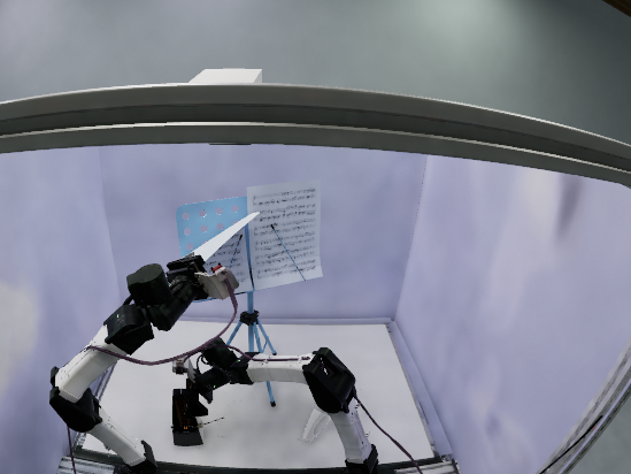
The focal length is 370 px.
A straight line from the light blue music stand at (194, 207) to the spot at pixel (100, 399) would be 80.4 cm long.
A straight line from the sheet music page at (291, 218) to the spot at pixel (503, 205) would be 57.1 cm long.
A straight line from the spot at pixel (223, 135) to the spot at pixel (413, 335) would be 138.1 cm long.
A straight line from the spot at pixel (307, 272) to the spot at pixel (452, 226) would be 49.6 cm long.
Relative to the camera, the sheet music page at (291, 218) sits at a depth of 102.3 cm.
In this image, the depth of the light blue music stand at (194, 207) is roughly 89.5 cm.
